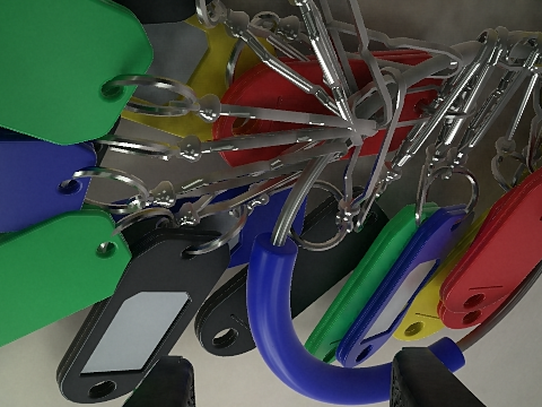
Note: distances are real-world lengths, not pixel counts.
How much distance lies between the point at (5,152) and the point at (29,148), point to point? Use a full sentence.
The point at (5,152) and the point at (29,148) are 3 mm apart.
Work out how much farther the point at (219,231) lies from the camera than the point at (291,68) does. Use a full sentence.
The depth of the point at (219,231) minus the depth of the point at (291,68) comes out to 22 mm.
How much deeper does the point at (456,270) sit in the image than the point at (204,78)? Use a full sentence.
Relative to the camera, the point at (456,270) is deeper than the point at (204,78) by 52 mm.
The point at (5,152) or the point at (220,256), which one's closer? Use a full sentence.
Between the point at (5,152) and the point at (220,256), the nearer to the camera turns out to be the point at (5,152).
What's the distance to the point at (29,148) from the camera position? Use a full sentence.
Looking through the camera, the point at (29,148) is about 114 mm away.
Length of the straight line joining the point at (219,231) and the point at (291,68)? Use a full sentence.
The segment joining the point at (219,231) and the point at (291,68) has a length of 37 mm.
